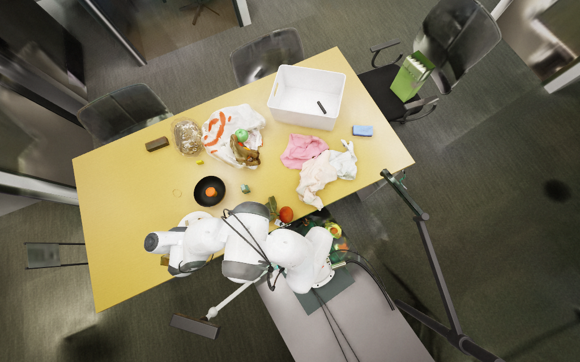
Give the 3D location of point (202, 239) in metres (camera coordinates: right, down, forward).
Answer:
(-0.227, 0.152, 0.579)

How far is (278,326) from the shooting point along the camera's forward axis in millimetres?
1111

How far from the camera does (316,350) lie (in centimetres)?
107.2

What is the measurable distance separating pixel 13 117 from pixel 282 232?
2458 millimetres

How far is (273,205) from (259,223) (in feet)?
1.82

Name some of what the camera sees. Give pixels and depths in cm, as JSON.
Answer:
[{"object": "pink cloth", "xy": [292, 160], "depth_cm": 125.8}, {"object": "light grey cloth", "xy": [342, 161], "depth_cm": 119.1}, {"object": "white plastic bin", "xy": [303, 108], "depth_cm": 135.0}, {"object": "pale peach cloth", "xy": [325, 173], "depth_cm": 116.4}, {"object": "white plastic bag", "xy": [221, 134], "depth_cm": 122.4}]

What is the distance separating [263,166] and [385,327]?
1.02m

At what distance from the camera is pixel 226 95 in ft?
4.66

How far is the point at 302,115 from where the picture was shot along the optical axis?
1.20 m

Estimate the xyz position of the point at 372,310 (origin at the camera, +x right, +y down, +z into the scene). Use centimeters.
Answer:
(41.1, 64.4, 110.3)

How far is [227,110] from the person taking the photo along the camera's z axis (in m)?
1.23

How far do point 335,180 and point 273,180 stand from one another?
0.34 metres

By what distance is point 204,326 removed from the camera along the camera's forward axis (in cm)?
74.7

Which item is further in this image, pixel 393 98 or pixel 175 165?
pixel 393 98

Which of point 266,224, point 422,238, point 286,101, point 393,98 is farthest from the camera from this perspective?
point 393,98

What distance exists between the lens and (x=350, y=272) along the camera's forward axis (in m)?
1.16

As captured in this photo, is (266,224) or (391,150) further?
(391,150)

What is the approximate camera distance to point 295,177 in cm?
123.2
